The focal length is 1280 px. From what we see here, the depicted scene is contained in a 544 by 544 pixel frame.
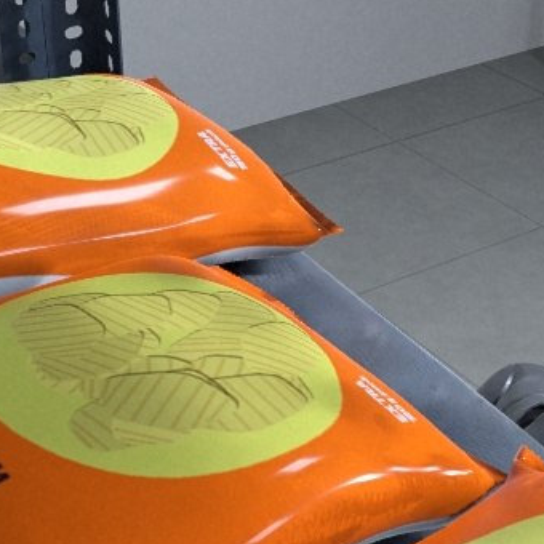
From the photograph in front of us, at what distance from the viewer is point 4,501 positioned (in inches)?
17.03

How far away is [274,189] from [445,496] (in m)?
0.23

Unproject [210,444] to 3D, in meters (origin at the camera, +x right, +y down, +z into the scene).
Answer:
(-0.022, 0.062, 0.457)

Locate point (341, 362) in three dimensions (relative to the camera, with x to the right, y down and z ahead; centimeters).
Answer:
(2.8, 3.6, 51.1)

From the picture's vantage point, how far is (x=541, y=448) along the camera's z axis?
1.812 feet

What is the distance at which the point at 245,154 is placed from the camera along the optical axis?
26.49 inches

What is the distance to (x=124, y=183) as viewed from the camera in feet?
2.09

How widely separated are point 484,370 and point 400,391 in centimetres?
217.9

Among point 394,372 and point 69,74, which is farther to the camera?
point 69,74

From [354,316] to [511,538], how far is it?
0.787ft

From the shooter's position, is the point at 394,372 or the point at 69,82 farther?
the point at 69,82

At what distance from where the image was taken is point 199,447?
455 millimetres

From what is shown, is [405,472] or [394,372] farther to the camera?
[394,372]

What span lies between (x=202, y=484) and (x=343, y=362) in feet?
0.31

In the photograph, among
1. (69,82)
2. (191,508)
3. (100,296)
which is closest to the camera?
(191,508)

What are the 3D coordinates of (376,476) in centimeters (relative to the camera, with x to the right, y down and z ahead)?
(3.8, 7.3, 45.7)

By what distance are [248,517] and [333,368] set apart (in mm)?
89

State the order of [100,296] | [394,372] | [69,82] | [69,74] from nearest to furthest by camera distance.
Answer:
[100,296] < [394,372] < [69,82] < [69,74]

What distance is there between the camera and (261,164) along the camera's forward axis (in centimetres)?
67.4

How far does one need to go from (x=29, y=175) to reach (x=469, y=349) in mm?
2248

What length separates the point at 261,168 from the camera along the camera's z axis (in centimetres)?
66.9

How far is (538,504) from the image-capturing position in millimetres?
427

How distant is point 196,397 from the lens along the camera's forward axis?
0.48m
